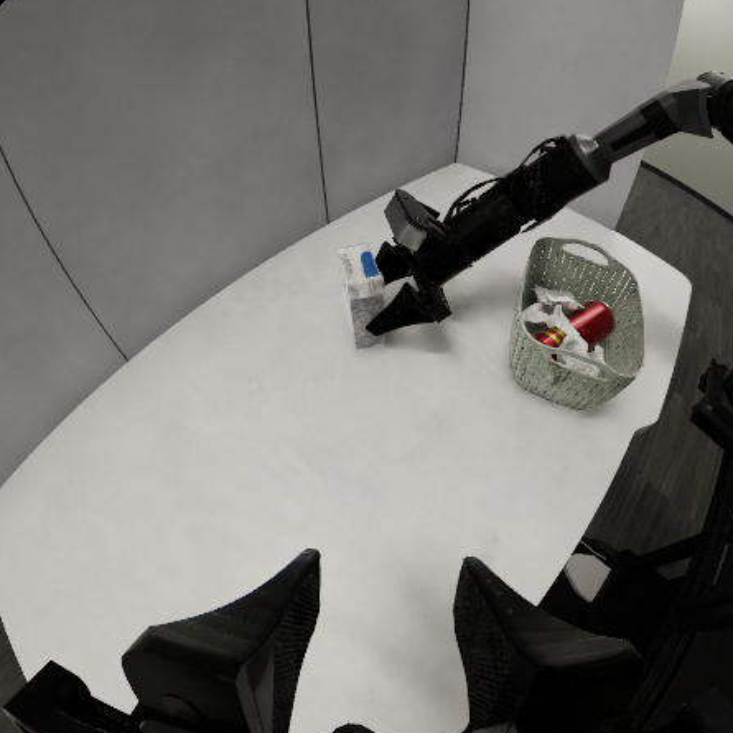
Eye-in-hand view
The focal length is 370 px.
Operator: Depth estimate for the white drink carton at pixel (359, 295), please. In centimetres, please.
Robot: Approximately 37.7 cm.
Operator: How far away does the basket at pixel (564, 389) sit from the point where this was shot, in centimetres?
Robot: Approximately 35.4 cm.
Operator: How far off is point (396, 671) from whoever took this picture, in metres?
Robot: Approximately 0.242 m.
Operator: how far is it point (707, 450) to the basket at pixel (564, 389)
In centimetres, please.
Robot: Approximately 140.3 cm.
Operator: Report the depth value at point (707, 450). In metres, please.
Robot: Approximately 1.035 m.
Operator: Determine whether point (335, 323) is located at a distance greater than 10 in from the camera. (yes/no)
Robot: Yes.
